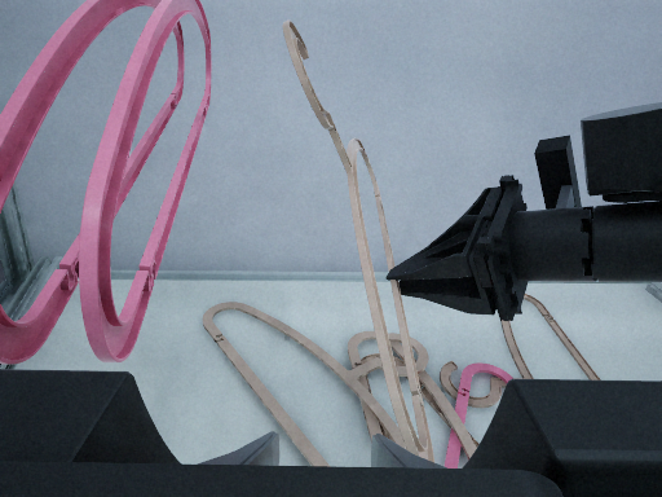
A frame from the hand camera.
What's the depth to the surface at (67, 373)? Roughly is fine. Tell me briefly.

5 cm or so.

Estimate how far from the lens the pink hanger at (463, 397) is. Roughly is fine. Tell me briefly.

The camera is 57 cm from the pink hanger at (463, 397).

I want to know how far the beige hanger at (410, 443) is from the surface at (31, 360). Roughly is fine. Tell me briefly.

It comes to 51 cm.

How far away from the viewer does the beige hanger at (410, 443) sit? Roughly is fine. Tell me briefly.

Approximately 23 cm.

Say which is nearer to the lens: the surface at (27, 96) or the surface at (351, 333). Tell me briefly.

It looks like the surface at (27, 96) is nearer.

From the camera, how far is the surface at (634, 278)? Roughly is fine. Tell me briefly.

It's 32 cm away.

